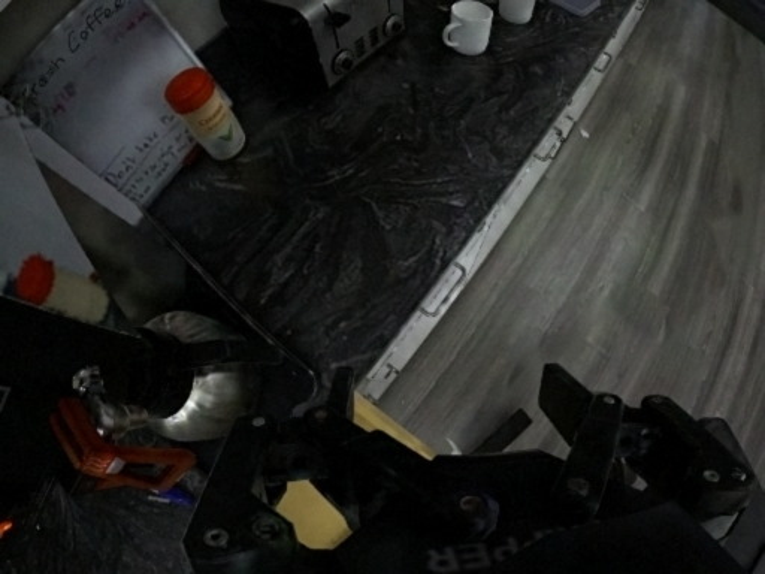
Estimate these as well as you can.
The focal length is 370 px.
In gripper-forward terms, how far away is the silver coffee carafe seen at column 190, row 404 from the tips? approx. 6.7 in
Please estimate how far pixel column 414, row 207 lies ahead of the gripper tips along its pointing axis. approx. 15.5 in
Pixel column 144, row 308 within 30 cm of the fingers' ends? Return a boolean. false
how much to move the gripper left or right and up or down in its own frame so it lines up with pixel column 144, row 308 left by 13.5 in, down by 1.6 in
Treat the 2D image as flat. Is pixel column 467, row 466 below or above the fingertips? below
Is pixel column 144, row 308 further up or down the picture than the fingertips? up
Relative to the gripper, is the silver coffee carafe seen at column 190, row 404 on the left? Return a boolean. true
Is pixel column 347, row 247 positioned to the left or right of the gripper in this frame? left
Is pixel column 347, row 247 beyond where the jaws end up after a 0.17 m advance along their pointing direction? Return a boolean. true
